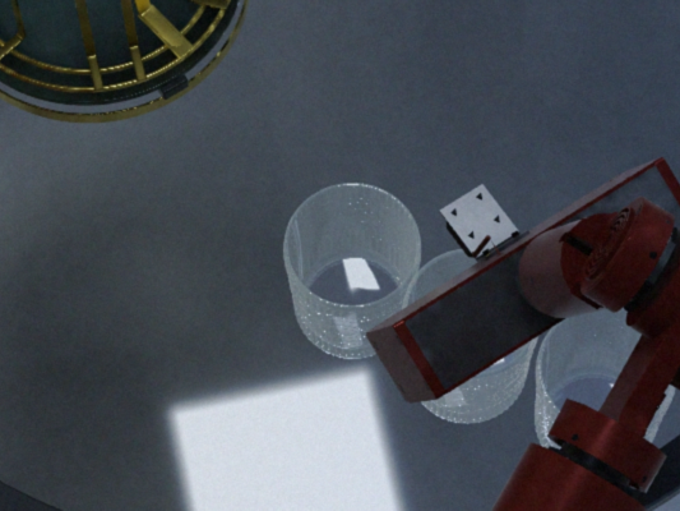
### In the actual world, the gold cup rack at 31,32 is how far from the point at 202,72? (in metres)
0.11 m

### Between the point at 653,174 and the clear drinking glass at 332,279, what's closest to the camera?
the point at 653,174

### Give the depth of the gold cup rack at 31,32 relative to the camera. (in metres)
1.67 m

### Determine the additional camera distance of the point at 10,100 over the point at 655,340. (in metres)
0.48 m

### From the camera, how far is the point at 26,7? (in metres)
1.67 m

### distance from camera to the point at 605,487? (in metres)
1.15 m

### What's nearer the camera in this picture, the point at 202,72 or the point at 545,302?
the point at 545,302

